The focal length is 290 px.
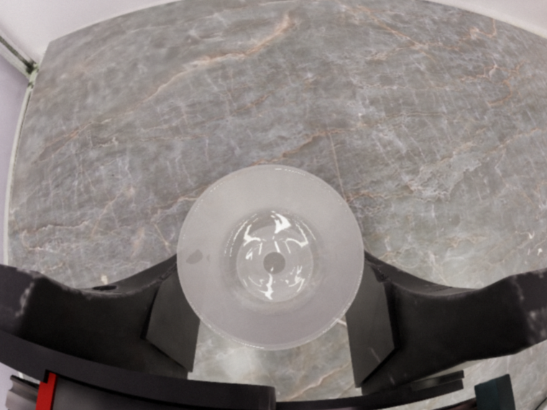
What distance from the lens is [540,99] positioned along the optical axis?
26.0 cm

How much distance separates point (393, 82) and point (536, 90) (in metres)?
0.258

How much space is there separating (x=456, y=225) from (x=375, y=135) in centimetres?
11.4

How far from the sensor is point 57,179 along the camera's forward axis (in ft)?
0.780

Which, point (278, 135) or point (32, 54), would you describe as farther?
point (32, 54)

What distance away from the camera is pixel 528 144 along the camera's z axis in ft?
0.805

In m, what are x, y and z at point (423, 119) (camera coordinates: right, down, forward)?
(0.148, -0.085, 0.248)

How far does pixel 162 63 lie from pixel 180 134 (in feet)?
0.306

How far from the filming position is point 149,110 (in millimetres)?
250

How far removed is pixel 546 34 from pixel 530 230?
44.0 cm

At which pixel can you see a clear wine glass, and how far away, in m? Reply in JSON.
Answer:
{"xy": [278, 238], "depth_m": 0.173}

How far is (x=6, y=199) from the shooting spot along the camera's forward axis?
25.1 cm

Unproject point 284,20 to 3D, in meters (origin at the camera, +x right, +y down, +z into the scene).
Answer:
(0.012, -0.205, 0.272)

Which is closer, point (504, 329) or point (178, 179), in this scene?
point (504, 329)

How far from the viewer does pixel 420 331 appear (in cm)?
6.1

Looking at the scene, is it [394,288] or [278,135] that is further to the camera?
[278,135]

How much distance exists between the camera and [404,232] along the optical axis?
8.94 inches

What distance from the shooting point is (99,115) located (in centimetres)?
25.1
